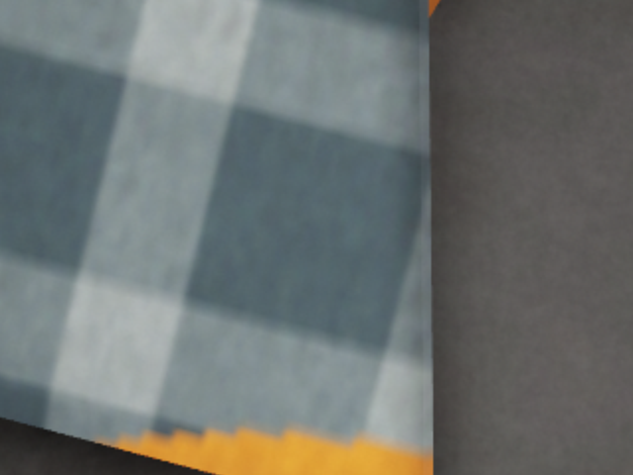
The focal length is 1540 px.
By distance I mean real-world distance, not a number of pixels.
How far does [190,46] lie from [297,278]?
3.2 cm

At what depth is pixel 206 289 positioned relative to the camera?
0.636ft

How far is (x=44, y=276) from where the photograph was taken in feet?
0.640

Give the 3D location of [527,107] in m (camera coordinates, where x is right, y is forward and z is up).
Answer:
(0.031, 0.226, 0.019)

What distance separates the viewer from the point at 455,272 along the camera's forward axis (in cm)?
21.7

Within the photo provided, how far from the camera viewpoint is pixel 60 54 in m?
0.194

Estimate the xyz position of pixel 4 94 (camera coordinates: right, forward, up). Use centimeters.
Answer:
(-3.9, 19.5, 1.8)

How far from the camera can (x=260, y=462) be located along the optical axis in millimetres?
195

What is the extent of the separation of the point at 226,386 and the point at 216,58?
4.1 centimetres

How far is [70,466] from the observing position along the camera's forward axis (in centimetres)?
20.6

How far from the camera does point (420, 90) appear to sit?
0.191 meters

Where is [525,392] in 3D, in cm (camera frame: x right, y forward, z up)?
(2.9, 21.1, -2.1)

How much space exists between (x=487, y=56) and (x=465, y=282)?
36mm

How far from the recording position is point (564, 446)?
0.209 meters

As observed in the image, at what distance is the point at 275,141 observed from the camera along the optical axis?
193 millimetres
